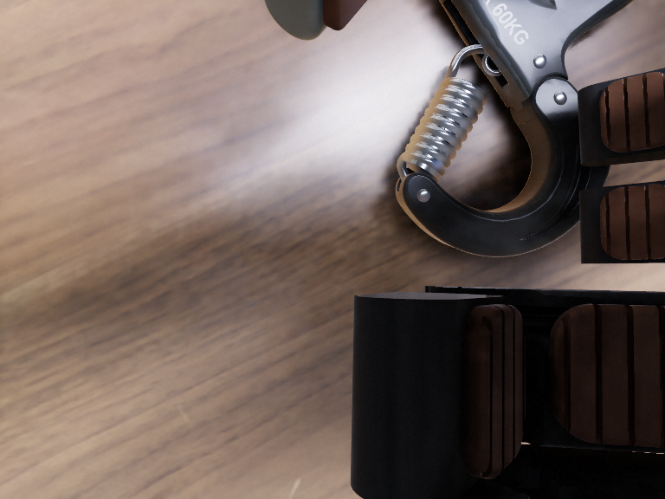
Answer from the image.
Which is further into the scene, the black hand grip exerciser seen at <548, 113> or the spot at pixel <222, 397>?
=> the spot at pixel <222, 397>
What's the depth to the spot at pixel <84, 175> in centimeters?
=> 15.6 centimetres
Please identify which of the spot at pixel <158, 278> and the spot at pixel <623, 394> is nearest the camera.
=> the spot at pixel <623, 394>
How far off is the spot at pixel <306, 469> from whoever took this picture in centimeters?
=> 17.0 centimetres
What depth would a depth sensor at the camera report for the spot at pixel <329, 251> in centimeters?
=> 16.3 centimetres
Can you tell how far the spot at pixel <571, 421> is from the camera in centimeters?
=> 6.2 centimetres
